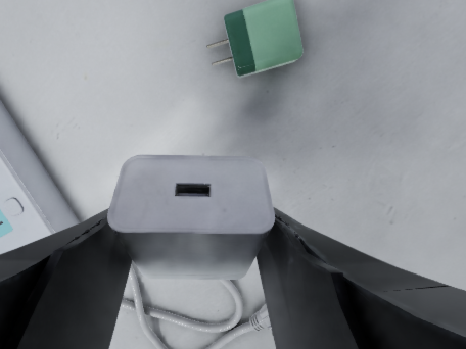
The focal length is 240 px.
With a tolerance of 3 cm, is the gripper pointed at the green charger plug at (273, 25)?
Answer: No
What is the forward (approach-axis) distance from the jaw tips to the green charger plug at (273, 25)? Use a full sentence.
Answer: In the gripper's forward direction, the gap from the tips to the green charger plug at (273, 25) measures 103 mm.
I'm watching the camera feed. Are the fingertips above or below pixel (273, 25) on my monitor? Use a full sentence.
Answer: The fingertips appear below pixel (273, 25) in the picture.
